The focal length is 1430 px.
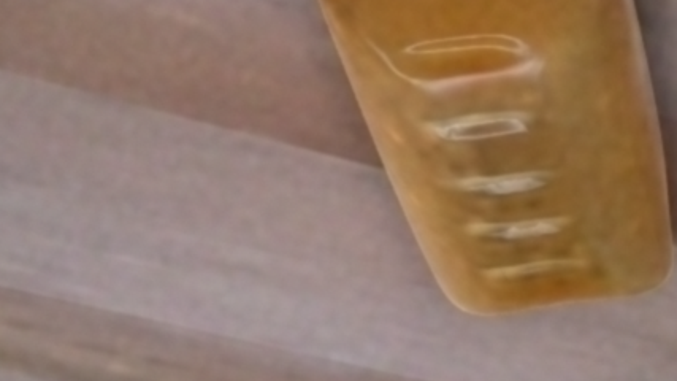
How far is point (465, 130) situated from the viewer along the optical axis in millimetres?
248

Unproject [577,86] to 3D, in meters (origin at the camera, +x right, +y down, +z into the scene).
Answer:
(0.041, -0.018, 0.241)

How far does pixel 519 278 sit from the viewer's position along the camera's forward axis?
0.915 ft

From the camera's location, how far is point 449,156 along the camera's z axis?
253 mm

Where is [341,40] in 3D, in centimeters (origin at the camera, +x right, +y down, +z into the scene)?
(0.1, -2.6, 24.6)

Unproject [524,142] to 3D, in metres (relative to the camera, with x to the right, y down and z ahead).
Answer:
(0.032, -0.008, 0.248)

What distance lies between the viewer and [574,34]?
23.5cm

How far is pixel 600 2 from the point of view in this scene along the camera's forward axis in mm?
235

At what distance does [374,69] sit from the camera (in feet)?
0.799

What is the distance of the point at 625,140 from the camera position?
258mm

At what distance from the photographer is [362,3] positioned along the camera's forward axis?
24.1cm

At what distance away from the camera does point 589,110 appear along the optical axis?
246 millimetres
